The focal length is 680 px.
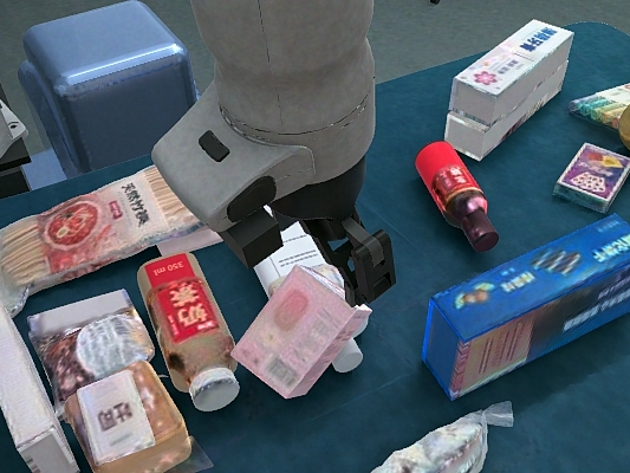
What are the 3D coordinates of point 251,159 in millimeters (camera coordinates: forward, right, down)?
(364, -34, -41)

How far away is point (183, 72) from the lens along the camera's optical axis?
40.41 inches

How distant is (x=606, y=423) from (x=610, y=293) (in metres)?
0.12

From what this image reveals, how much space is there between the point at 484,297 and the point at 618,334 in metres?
0.17

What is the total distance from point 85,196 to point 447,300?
426 mm

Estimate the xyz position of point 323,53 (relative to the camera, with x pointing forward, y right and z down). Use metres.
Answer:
(0.312, 0.004, -0.083)

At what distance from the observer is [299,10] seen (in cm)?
28.8

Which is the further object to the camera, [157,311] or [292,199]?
[157,311]

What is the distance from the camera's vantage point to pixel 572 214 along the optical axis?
0.77m

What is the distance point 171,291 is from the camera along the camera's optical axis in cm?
62.3

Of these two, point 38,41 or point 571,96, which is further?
point 38,41

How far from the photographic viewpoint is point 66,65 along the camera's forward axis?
0.97m

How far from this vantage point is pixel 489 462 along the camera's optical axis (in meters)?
0.56

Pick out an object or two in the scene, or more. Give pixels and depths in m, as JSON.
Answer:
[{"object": "blue cookie box", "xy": [487, 309], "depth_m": 0.563}, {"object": "pink small box", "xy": [288, 324], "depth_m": 0.576}, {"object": "bread", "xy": [135, 414], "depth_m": 0.540}, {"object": "white narrow box", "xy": [20, 384], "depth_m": 0.542}]

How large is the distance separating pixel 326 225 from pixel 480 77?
443 millimetres

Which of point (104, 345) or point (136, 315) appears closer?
point (104, 345)

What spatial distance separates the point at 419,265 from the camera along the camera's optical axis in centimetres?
72.0

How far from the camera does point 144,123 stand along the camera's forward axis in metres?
1.04
